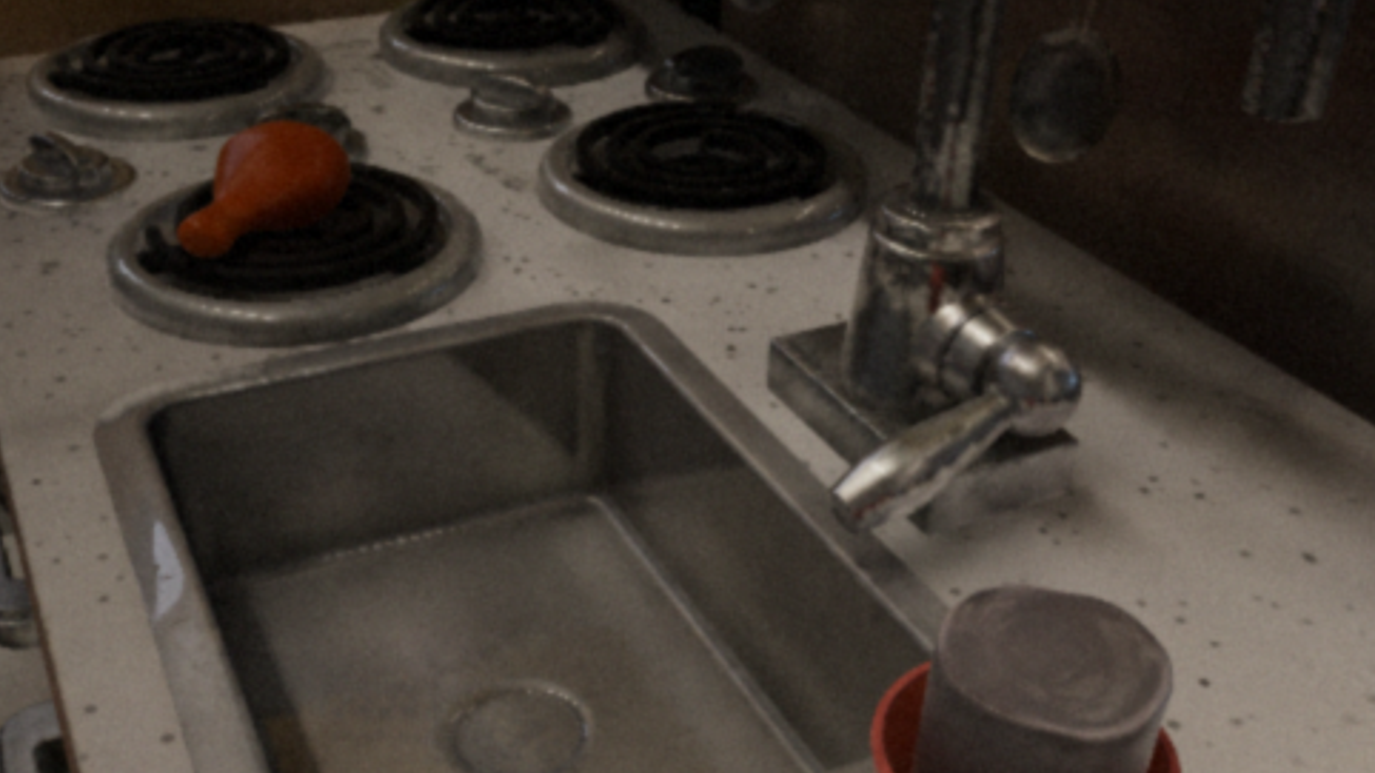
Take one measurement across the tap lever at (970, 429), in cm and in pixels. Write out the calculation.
Physical span: about 6.3 cm
Endpoints: (895, 521), (1044, 339)
Apparent span = sqrt((1044 - 895)^2 + (521 - 339)^2) = 235 px
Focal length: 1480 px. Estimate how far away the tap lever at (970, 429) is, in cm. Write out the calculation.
Distance = focal length * physical span / apparent span = 1480 * 6.3 / 235 = 39.7 cm
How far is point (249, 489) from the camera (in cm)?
48.3
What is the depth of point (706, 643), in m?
0.47
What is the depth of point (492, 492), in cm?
52.4
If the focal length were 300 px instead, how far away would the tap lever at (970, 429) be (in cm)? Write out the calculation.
Distance = focal length * physical span / apparent span = 300 * 6.3 / 235 = 8.0 cm
